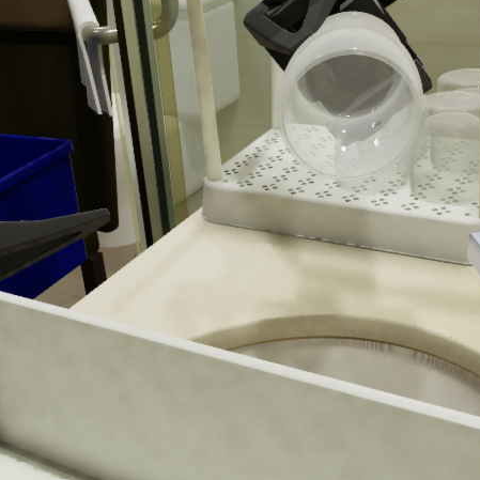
will need to grip the clear glass at (x=337, y=87), how wide is it
Answer: 7.3 cm
Find the depth of the clear glass at (x=337, y=87).
Answer: 45.8 cm
How long would a straight line from the white drying tray at (x=307, y=201) to the clear glass at (x=337, y=87) be?
Answer: 31.7 cm
